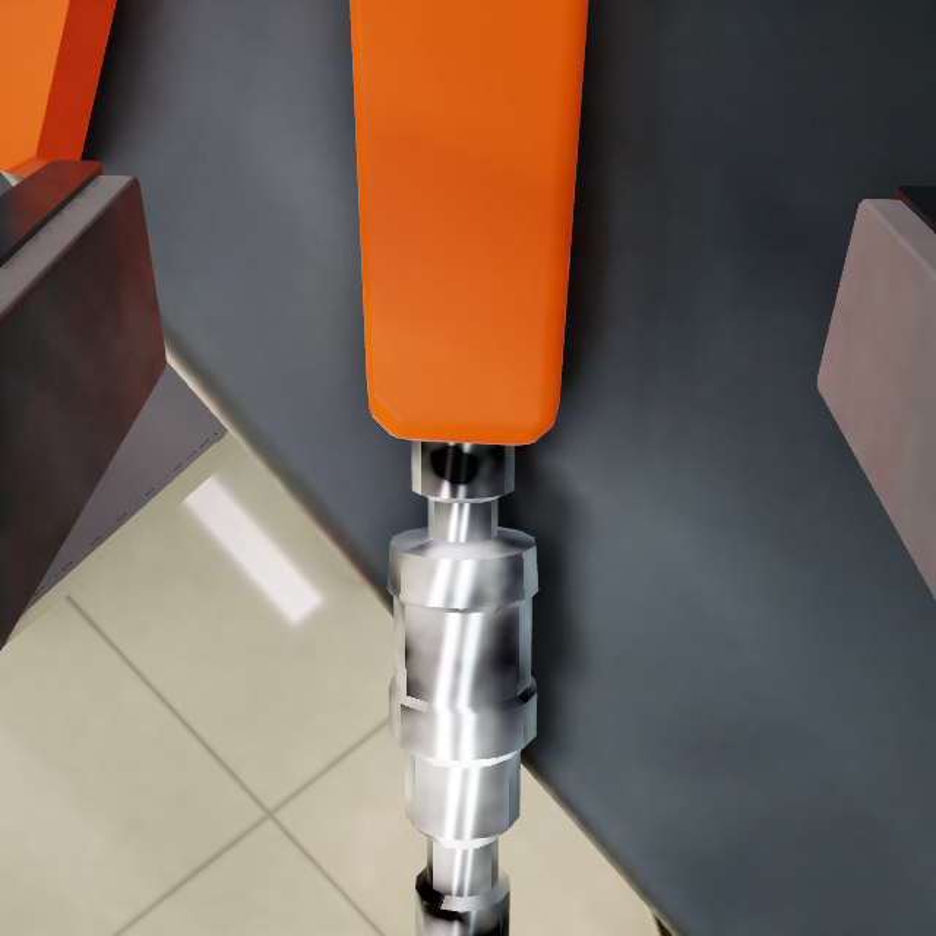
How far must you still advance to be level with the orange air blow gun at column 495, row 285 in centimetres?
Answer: Still 2.9 centimeters.
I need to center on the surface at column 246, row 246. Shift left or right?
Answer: Should be left.
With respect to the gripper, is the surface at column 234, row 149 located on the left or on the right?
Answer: Left, I think.
